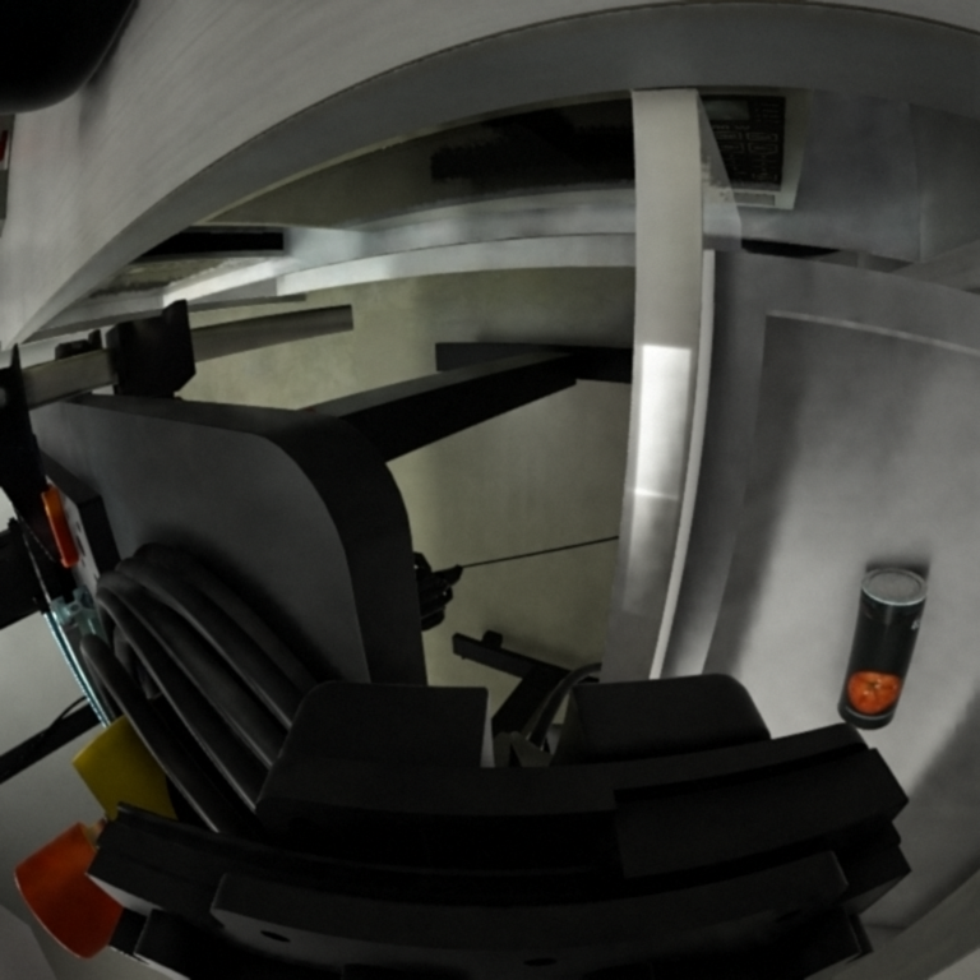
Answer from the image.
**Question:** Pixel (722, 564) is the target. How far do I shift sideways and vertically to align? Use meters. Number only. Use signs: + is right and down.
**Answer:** [0.073, -0.050]

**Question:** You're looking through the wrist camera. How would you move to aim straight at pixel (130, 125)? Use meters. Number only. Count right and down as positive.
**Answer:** [-0.179, -0.239]

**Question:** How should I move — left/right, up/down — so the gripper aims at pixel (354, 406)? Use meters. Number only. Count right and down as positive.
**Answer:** [-0.144, -0.031]

